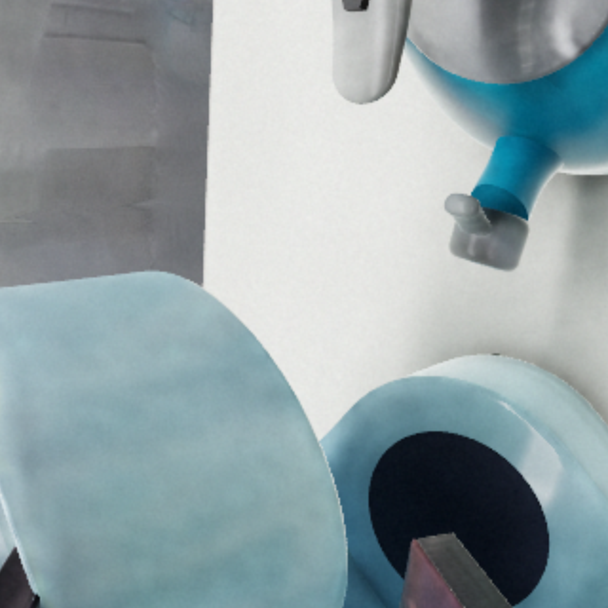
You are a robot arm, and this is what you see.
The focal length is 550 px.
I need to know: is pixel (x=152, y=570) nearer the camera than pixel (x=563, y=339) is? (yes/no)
Yes.
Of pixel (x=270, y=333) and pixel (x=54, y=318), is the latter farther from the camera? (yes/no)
No.
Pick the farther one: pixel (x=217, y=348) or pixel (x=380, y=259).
Pixel (x=380, y=259).
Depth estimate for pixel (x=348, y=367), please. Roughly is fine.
28 cm.
